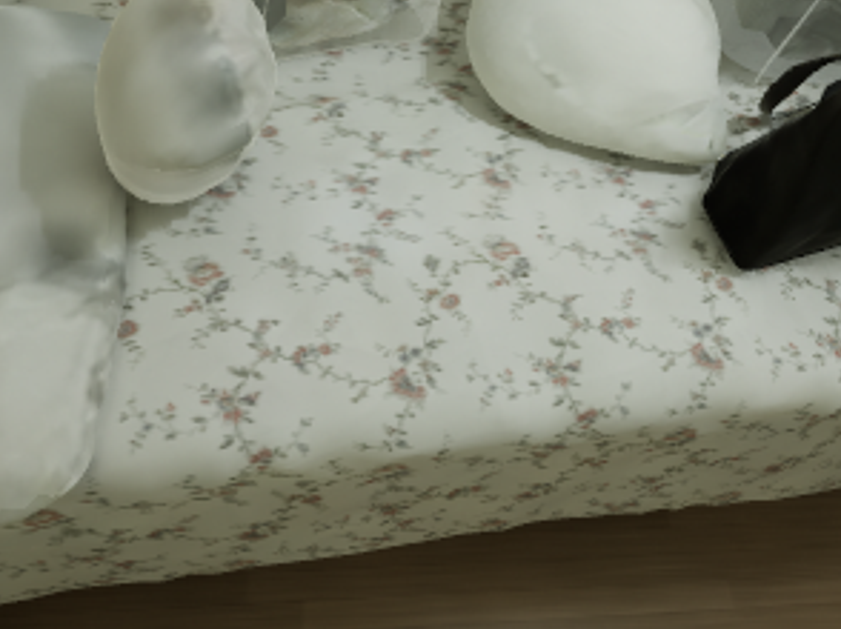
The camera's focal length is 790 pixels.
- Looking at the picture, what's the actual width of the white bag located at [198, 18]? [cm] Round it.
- ~20 centimetres
